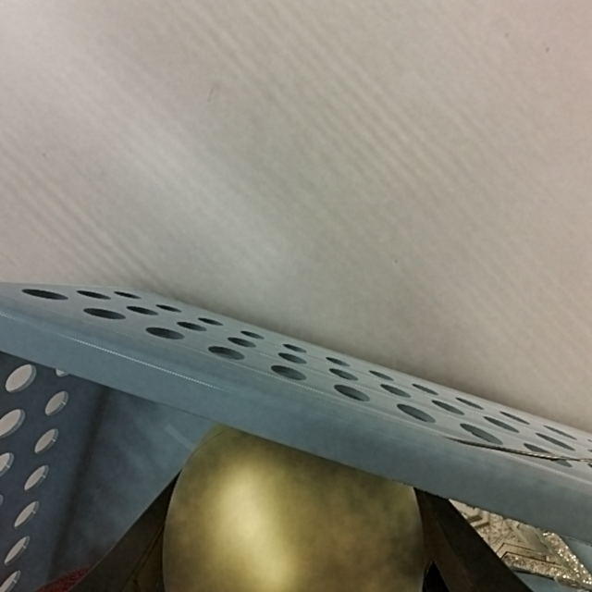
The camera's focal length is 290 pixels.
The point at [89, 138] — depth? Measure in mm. 124
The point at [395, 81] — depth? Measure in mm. 116
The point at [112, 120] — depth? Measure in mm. 123
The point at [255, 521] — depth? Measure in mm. 48
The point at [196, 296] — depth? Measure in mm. 125
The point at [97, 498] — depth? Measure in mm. 130
